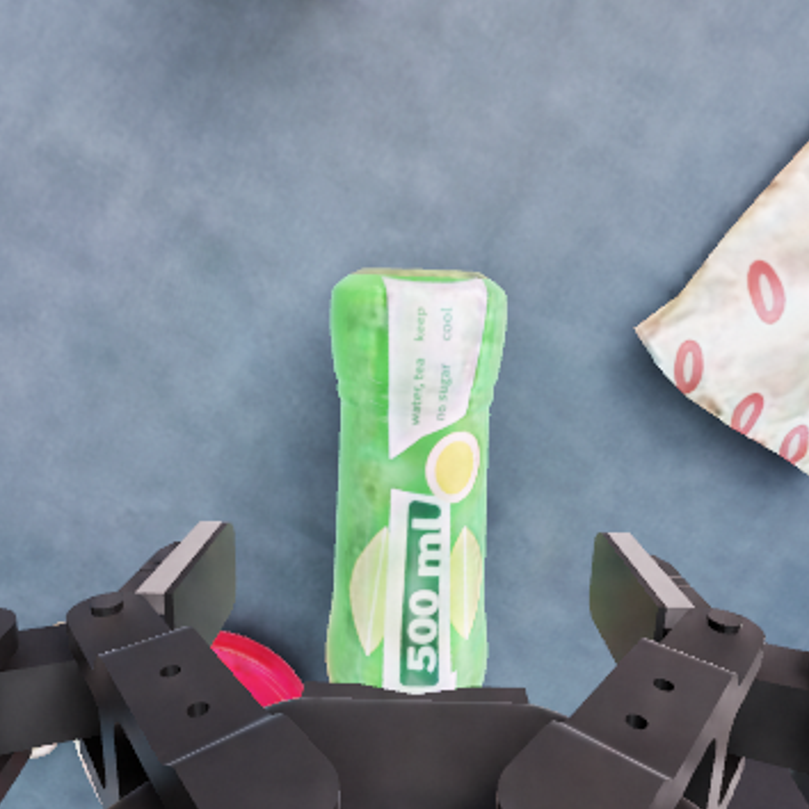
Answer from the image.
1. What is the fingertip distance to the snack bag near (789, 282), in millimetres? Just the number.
183
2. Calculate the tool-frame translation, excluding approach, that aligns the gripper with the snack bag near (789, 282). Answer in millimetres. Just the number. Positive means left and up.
[-141, 67]
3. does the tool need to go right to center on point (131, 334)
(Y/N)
N
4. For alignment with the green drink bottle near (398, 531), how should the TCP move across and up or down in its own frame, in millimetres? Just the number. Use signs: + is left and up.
[5, -17]
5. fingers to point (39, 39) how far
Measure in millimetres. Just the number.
243
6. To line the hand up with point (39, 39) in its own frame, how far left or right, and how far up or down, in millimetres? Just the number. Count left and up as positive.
[143, 157]
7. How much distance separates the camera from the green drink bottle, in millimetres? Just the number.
210
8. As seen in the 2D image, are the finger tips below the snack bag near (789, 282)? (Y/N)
Y
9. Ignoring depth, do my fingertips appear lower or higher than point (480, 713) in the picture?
higher
